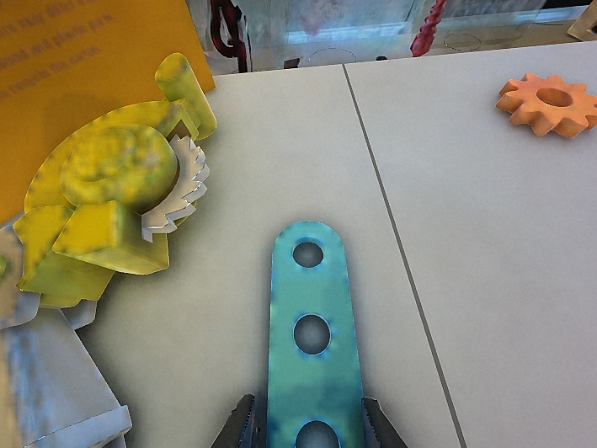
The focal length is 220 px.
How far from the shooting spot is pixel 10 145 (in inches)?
4.41

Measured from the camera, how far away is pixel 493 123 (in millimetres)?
156

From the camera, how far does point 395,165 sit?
140mm

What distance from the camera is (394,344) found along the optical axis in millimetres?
93

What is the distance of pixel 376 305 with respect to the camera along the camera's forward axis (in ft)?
0.329

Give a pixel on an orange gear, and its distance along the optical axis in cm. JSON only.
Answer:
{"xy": [529, 99], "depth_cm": 15.2}

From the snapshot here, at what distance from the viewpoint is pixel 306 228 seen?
111 mm

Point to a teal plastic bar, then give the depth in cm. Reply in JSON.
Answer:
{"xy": [327, 398], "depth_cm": 7.8}

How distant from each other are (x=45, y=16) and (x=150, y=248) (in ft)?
0.403

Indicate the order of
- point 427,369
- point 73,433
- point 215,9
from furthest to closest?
point 215,9, point 427,369, point 73,433

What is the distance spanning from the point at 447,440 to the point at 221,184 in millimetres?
152

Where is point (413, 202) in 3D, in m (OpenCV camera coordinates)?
(0.063, -0.011, 0.127)

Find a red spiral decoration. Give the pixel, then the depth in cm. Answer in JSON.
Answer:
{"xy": [426, 31], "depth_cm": 77.9}

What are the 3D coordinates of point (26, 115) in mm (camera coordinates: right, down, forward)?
(-143, -57, 112)

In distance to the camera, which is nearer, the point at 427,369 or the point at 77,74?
the point at 427,369

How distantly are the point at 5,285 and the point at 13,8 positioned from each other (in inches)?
4.75

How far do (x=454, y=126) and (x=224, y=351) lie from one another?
191mm

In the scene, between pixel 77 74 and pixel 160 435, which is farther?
pixel 77 74

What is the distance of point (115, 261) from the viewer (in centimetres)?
8.2

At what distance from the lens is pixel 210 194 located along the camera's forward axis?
132 millimetres
